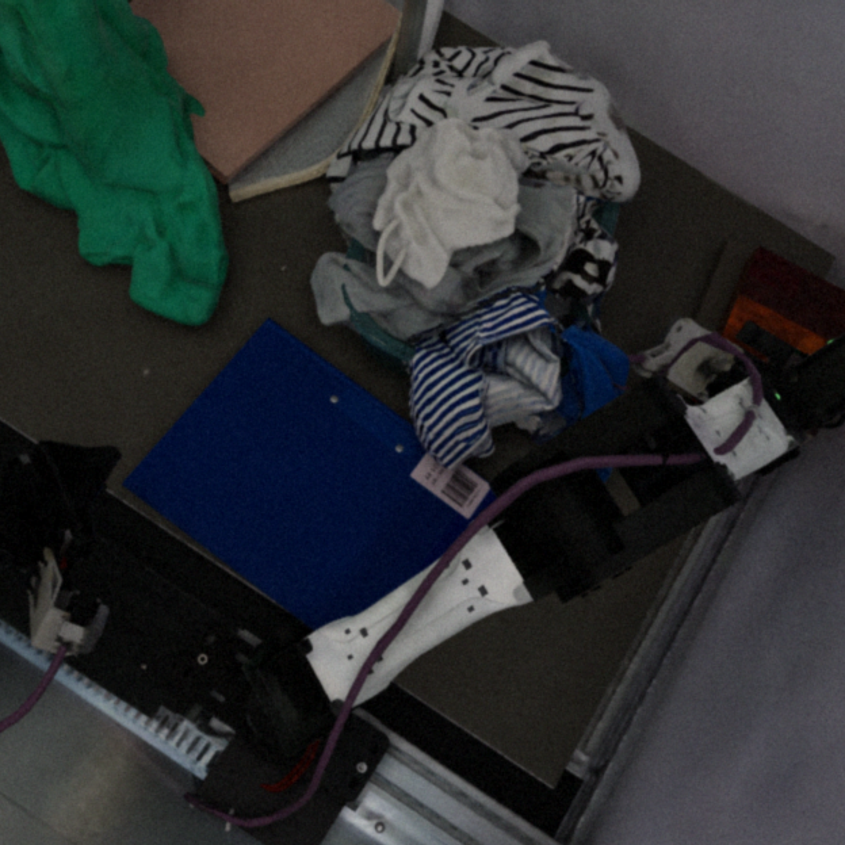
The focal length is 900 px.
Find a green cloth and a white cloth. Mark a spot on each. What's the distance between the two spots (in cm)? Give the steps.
Green cloth: at (133, 152), depth ≈ 88.2 cm
White cloth: at (462, 209), depth ≈ 81.1 cm
Gap across the image ≈ 32.4 cm
Depth gap = 88.2 - 81.1 = 7.1 cm
Total distance = sqrt(gap across the image^2 + depth gap^2) = sqrt(32.4^2 + 7.1^2) = 33.2 cm
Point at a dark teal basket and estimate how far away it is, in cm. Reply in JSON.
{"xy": [390, 351], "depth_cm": 85.3}
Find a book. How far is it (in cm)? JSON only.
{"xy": [714, 291], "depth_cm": 100.7}
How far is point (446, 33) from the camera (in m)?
1.091
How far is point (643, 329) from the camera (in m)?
1.009
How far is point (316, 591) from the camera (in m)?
0.866
